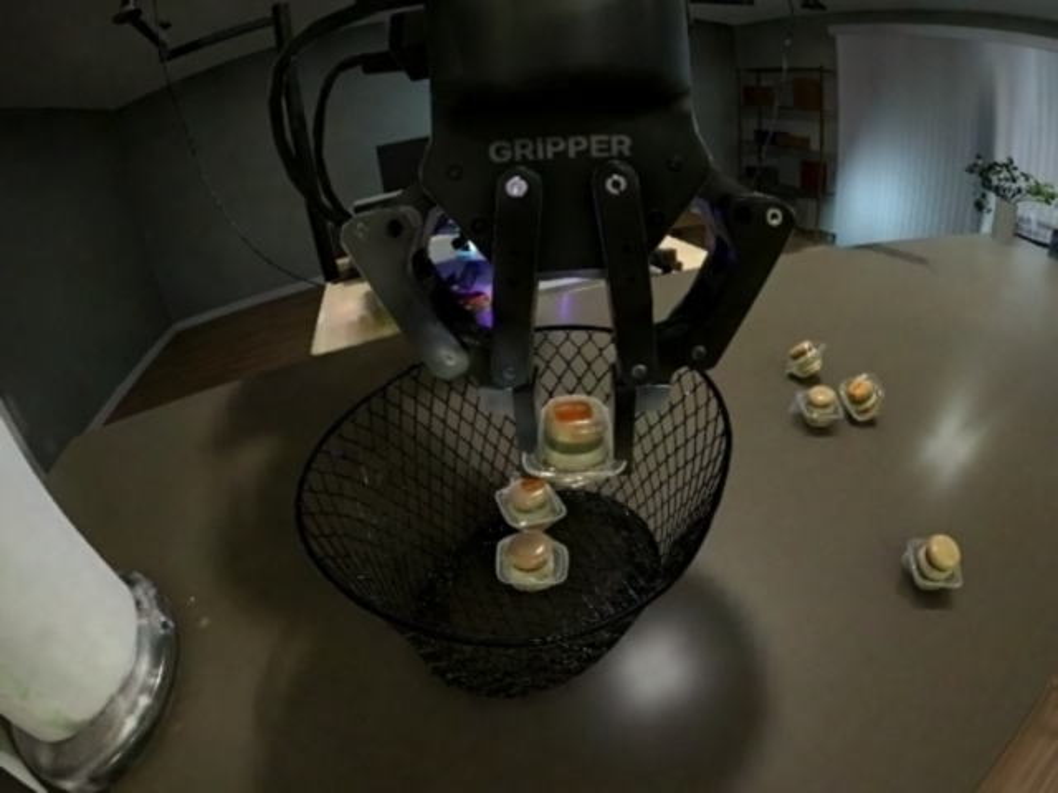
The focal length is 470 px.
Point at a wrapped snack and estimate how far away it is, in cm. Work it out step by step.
Location: (587, 445)
Edges: (520, 457), (611, 428)
Apparent span = √((611 − 520)² + (457 − 428)²) = 96 px
Physical span ≈ 3.3 cm
Depth = focal length × physical span ÷ apparent span = 470 × 3.3 ÷ 96 = 16.2 cm
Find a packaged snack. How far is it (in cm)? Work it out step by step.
Location: (533, 565)
Edges: (495, 560), (568, 560)
Apparent span = 568 − 495 = 73 px
Physical span ≈ 3.9 cm
Depth = focal length × physical span ÷ apparent span = 470 × 3.9 ÷ 73 = 25.1 cm
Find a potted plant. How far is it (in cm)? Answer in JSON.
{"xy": [989, 184], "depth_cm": 85.2}
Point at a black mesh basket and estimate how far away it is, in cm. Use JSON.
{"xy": [420, 633], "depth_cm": 11.6}
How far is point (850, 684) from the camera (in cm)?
16.3
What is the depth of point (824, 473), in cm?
28.9
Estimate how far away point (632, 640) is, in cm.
21.4
